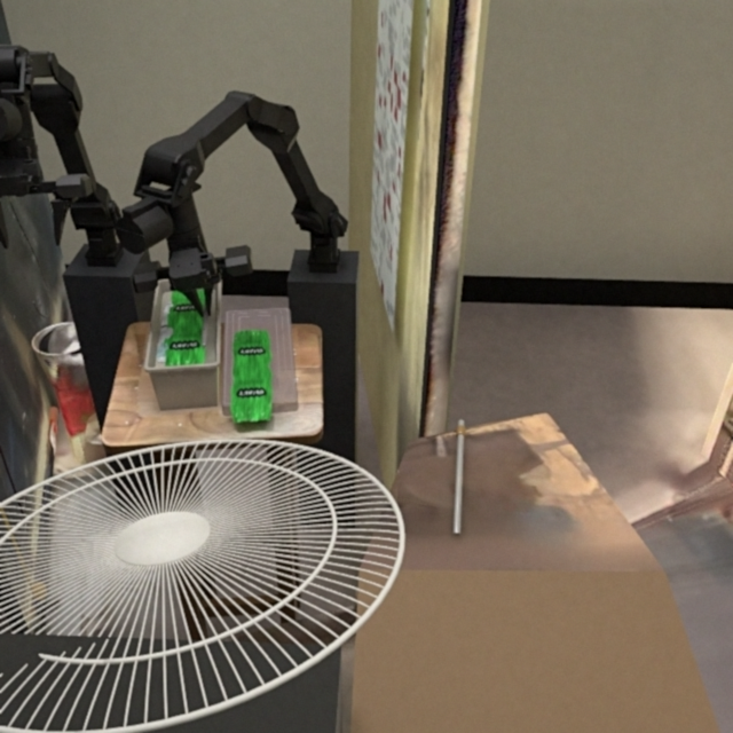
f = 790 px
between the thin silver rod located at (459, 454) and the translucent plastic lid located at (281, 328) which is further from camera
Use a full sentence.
Of the thin silver rod located at (459, 454) and the translucent plastic lid located at (281, 328), the camera is farther from the translucent plastic lid.
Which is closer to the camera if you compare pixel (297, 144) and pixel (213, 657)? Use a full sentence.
From the camera's viewpoint, the closer of pixel (297, 144) and pixel (213, 657) is pixel (213, 657).
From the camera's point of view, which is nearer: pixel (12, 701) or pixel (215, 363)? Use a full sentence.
Between pixel (12, 701) and pixel (215, 363), the one closer to the camera is pixel (12, 701).
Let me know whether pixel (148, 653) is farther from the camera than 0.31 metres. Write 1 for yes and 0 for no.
1
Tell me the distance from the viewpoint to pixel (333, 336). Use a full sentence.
From where the picture was taken, pixel (333, 336) is about 1.67 metres away.
